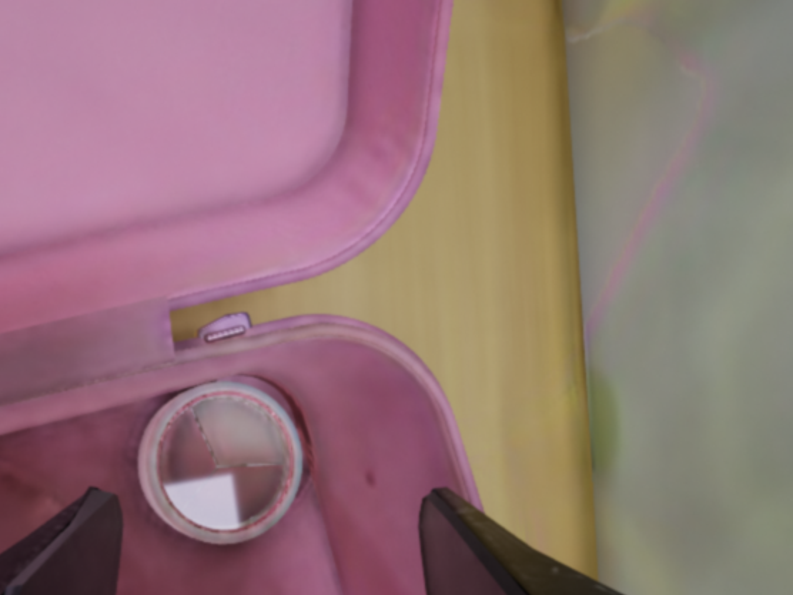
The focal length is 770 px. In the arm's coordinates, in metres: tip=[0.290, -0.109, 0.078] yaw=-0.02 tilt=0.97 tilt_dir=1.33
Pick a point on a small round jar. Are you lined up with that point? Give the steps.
Small round jar: at (221, 485)
Spot straight below the gripper: (177, 476)
Gap right in the picture ≈ 0.013 m
Gap up in the picture ≈ -0.003 m
Picture right, in the arm's axes = (cos(yaw), sin(yaw)) = (cos(-0.02), sin(-0.02)) = (1.000, -0.020)
Picture up, in the arm's axes = (-sin(yaw), cos(yaw)) = (0.020, 1.000)
Move = gap right * picture right + gap up * picture up = 0.013 * (1.000, -0.020) + (-0.003) * (0.020, 1.000) = (0.013, -0.003) m
Target = tip + move = (0.290, -0.109) + (0.013, -0.003) = (0.303, -0.112) m
Distance to move = sqrt(0.013^2 + (-0.003)^2) = 0.013 m
Lined up (within 0.02 m)? 0.013 < 0.02, so yes
